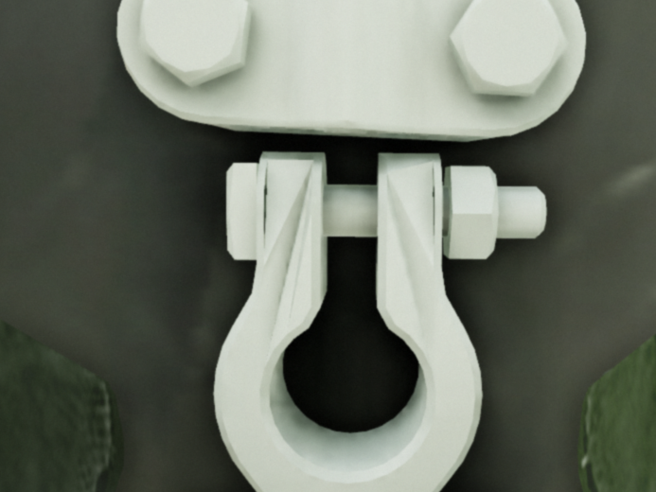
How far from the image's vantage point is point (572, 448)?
0.315 ft

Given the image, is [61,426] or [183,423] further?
[183,423]

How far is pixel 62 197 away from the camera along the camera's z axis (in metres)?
0.097

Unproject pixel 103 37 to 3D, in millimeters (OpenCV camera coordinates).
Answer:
(-27, -25, 95)

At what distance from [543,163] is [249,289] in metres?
0.039

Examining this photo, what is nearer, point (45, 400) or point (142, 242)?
point (45, 400)

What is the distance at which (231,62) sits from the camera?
0.077 m

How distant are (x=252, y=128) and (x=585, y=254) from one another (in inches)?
1.70

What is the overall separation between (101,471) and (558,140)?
64mm

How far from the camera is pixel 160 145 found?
0.096 m

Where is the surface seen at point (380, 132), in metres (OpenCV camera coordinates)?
(0.006, -0.012, 0.084)

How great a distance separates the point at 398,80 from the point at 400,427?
0.130ft

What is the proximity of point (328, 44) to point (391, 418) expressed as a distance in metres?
0.047

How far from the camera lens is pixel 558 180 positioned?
0.093 meters

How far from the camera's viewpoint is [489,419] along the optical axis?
96 millimetres

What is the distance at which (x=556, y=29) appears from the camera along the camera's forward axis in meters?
0.074

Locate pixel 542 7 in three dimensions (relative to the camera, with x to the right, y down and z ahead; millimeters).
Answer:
(21, -23, 74)

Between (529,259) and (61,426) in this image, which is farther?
(529,259)

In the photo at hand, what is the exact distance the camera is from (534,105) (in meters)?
0.079

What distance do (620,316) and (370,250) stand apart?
0.032 metres

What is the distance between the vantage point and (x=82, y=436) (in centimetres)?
7.5
